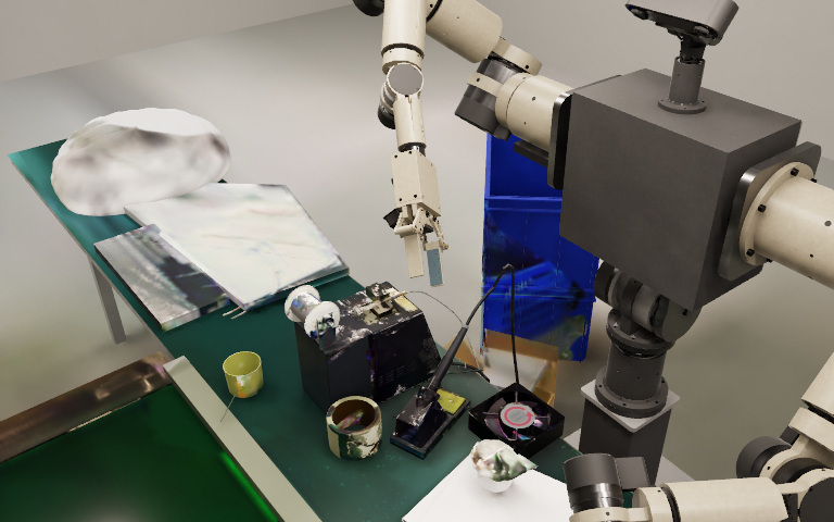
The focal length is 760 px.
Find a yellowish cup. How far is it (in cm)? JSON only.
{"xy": [251, 382], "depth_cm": 139.6}
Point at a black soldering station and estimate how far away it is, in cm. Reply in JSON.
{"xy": [355, 357], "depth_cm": 129.9}
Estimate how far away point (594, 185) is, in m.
1.235
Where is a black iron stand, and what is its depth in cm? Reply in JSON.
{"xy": [429, 415], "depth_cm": 129.1}
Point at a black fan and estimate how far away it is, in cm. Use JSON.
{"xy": [513, 405], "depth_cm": 133.0}
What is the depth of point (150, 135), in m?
2.100
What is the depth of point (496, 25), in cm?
139.3
